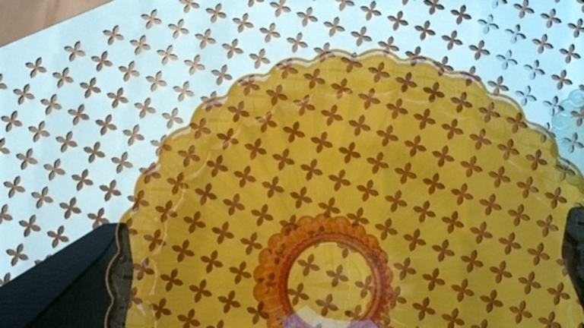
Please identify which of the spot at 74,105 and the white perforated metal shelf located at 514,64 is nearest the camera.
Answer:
The spot at 74,105
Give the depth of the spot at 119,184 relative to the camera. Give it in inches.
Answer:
~7.9 inches
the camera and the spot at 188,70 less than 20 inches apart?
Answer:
Yep
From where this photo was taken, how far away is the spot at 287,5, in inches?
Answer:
~8.3 inches
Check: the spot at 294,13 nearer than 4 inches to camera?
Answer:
Nope
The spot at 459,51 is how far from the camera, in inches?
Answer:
~8.2 inches
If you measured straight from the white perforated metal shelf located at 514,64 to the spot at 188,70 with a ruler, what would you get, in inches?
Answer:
~8.2 inches
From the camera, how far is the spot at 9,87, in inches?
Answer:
~8.1 inches
